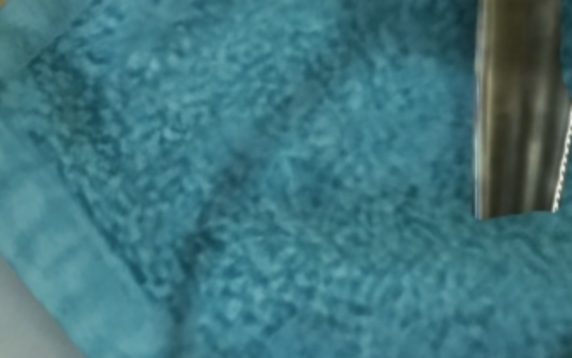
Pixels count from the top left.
Query: Give me the depth of point 365,35.
Result: Approximately 17.3 centimetres.
Query: I'd like the distance from the camera to point 298,270.
Result: Somewhere near 17.3 centimetres.
Query: How far is point 80,172 from where the picture was taken?
Result: It's 17.6 centimetres away.
Query: Where along the depth axis is point 394,281, counting from the camera?
Result: Somewhere near 17.2 centimetres.
Query: Length of the straight line joining point 298,270 and point 365,35?
Result: Somewhere around 3.5 centimetres.
Query: Looking at this photo, what's the depth of point 538,135?
Result: I'd say 17.2 centimetres.
Query: Checking: how far is point 486,256 from my camera right now?
Result: Maybe 17.1 centimetres.
Query: Point 42,179: less than 30 centimetres from camera? Yes or no?
Result: yes
